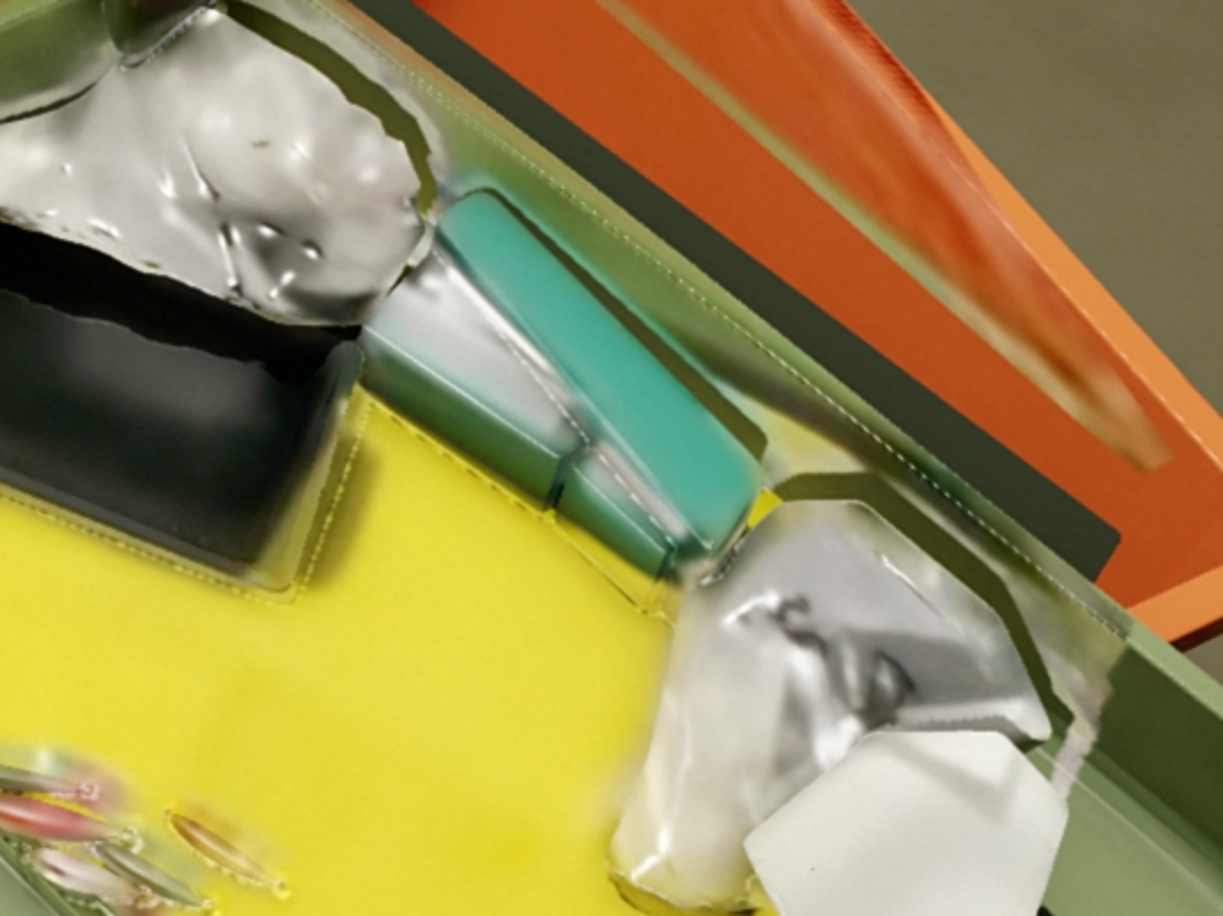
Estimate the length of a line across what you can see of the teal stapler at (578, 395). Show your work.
Real span ≈ 4.6 cm
Opposite edges: (500, 486), (631, 335)
Span in pixels = √((631 - 500)² + (486 - 335)²) = 200 px
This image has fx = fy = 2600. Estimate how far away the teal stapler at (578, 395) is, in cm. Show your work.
Distance from the camera = focal length × real span / span in pixels = 2600 × 4.6 / 200 = 59.8 cm
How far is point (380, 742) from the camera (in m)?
0.550
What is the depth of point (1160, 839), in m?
0.599
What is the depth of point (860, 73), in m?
0.760
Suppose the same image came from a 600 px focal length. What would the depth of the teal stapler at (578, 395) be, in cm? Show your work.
Distance from the camera = focal length × real span / span in pixels = 600 × 4.6 / 200 = 13.8 cm
